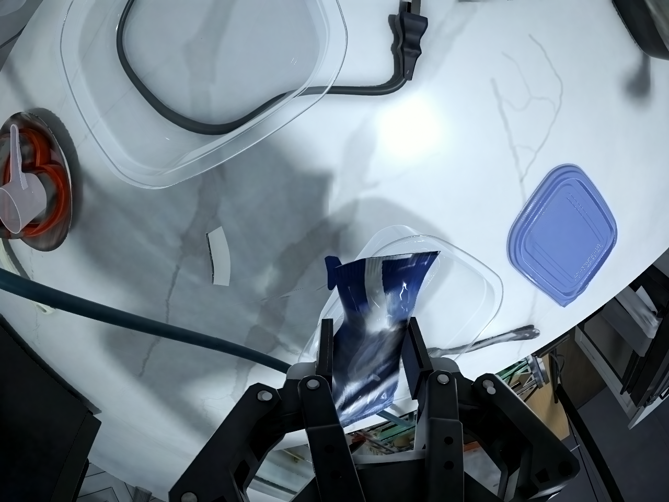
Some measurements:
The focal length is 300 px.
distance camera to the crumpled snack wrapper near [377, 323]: 11.8 cm
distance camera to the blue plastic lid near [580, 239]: 23.7 cm
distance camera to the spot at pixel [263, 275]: 24.6 cm
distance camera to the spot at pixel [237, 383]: 31.8 cm
